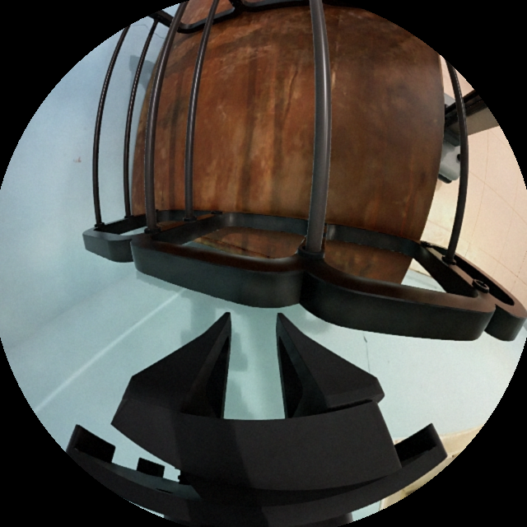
To point right at the spot at x=131, y=235, I need to shift 11.7 cm left and 4.2 cm up.
In the photo, the spot at x=331, y=226 is found to the right of the gripper.
The black rod located at x=324, y=104 lies to the gripper's right.
The gap from the gripper tips to the spot at x=324, y=165 is around 10.2 cm.
